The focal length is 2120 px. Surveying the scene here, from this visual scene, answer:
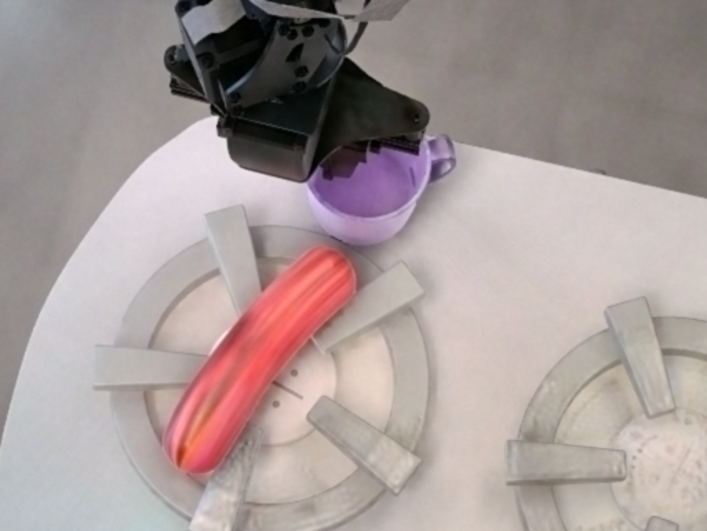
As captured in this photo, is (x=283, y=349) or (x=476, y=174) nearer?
(x=283, y=349)

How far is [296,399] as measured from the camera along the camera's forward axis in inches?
33.74

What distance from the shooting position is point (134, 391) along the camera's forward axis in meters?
0.853

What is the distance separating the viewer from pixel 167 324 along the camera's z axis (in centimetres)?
87.5

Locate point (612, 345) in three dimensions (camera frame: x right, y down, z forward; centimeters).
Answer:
(10.7, 3.3, 87.1)

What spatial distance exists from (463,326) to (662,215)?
0.098m

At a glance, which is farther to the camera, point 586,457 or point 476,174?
point 476,174

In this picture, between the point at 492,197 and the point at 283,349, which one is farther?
the point at 492,197

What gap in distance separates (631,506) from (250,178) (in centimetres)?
21.0

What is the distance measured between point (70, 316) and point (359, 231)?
0.125 meters

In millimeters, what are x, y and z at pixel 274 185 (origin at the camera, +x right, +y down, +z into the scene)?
(-33, -34, 894)

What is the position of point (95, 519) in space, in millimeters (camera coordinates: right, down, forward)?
(-104, 102, 853)

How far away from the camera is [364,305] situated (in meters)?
0.856

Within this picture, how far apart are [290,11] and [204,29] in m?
0.050

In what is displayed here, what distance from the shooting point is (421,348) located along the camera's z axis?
2.845 feet

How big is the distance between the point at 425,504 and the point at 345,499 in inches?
1.35

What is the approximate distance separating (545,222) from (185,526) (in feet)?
0.647

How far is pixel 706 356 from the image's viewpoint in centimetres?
87.4

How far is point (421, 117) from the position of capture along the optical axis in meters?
0.784

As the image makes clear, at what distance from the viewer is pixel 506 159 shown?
2.958ft

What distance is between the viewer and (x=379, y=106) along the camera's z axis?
788 mm
